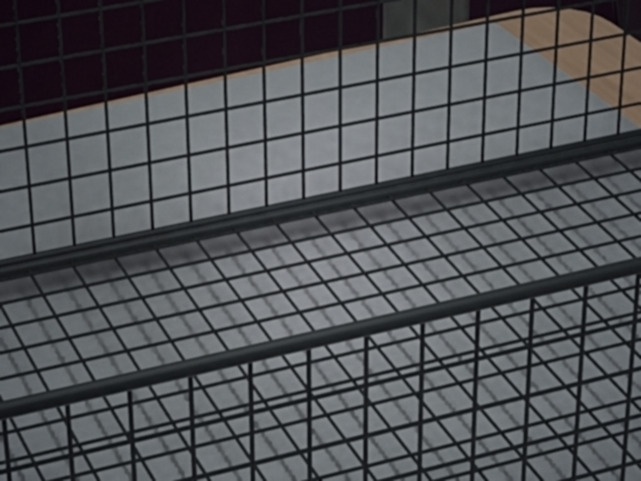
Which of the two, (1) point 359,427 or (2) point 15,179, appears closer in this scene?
(1) point 359,427

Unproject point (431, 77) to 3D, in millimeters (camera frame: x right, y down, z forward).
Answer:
(39, -58, 787)

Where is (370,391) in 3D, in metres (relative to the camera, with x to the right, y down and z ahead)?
(0.014, 0.042, 0.613)

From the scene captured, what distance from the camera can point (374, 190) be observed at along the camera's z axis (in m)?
0.693

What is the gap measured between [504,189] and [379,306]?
83 mm

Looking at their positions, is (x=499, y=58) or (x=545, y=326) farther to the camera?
(x=499, y=58)

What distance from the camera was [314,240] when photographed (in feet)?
2.251

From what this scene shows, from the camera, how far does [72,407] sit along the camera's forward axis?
0.607 m

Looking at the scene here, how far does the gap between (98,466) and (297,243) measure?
0.128 metres

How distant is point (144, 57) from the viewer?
64.3cm

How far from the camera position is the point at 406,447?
1.884ft

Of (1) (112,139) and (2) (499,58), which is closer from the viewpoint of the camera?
(2) (499,58)

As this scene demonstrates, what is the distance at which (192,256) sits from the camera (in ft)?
2.223

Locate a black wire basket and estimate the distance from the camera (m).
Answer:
[413,316], 0.463 m

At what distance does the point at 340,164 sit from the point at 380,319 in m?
0.229

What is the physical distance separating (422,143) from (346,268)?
87mm

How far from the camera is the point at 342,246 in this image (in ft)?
2.181

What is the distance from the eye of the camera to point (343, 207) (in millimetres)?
688
